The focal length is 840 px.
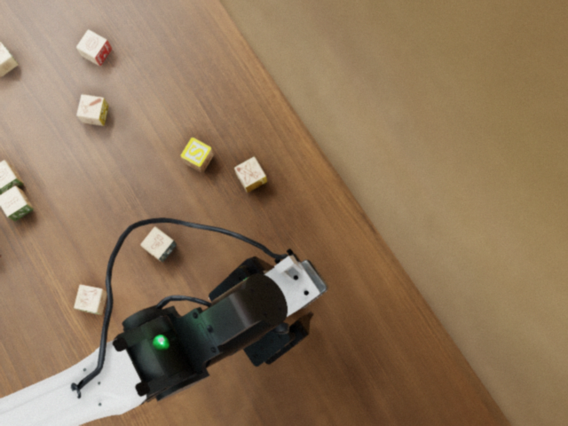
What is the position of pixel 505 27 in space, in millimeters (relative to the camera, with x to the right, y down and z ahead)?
(121, -101, 460)

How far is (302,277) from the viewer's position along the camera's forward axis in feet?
3.018

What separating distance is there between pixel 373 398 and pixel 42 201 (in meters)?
0.491

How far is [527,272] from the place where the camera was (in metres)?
0.655

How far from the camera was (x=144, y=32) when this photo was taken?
1.139 metres

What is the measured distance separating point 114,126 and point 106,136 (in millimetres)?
17

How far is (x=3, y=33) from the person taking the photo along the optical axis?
114.4cm

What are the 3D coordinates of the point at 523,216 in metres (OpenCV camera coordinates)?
(0.169, 0.002, 0.596)

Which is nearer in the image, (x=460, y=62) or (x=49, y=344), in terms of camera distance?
(x=460, y=62)

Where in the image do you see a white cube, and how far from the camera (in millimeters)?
(84, 299), 1035 millimeters

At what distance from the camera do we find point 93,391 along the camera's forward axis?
762mm

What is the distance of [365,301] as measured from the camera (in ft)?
3.466

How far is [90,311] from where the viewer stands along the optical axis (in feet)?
3.384

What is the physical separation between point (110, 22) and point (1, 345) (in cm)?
44.9

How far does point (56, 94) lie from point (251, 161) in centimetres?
28.4

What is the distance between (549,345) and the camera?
0.711 meters

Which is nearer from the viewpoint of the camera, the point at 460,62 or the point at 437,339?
the point at 460,62

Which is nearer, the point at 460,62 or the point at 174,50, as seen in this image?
the point at 460,62
